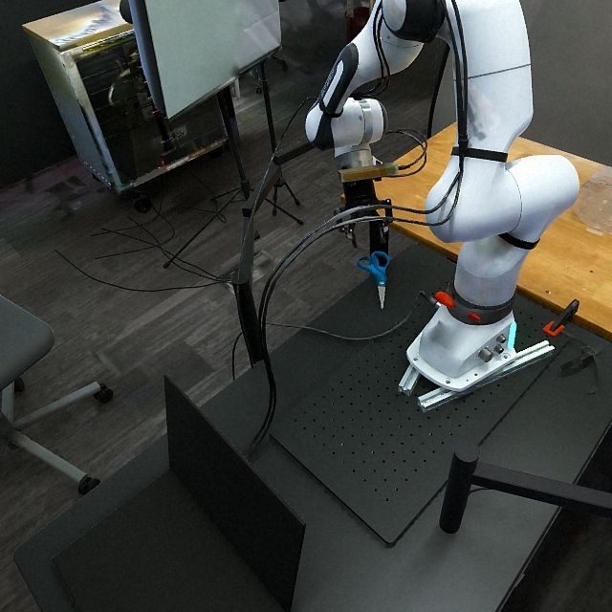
Question: Looking at this photo, what's the depth of the spot at (229, 474)?
Answer: Looks like 79.8 cm.

Question: Give the depth of the blue scissors at pixel (377, 269) relative to the camera.
Answer: I'd say 135.0 cm.

Question: Where along the depth axis is the chair at pixel (24, 338), counting from the camera?
Answer: The camera is 152.7 cm from the chair at pixel (24, 338).

Question: Need depth of the laptop at pixel (178, 560) from the camera.
Answer: 88.0 cm from the camera.

Question: Is it the spot at (376, 161) or the rectangular panel at pixel (173, 49) that's closer to the camera?
Answer: The spot at (376, 161) is closer to the camera.

Question: Compute the depth of the spot at (393, 11) in camera coordinates.
Answer: Approximately 81.1 cm.

Question: Checking: how far is the spot at (471, 336) from my camera right now?
Answer: The depth is 100.3 cm.

Question: Let me know the depth of the spot at (505, 296).
Answer: 97.3 cm or so.

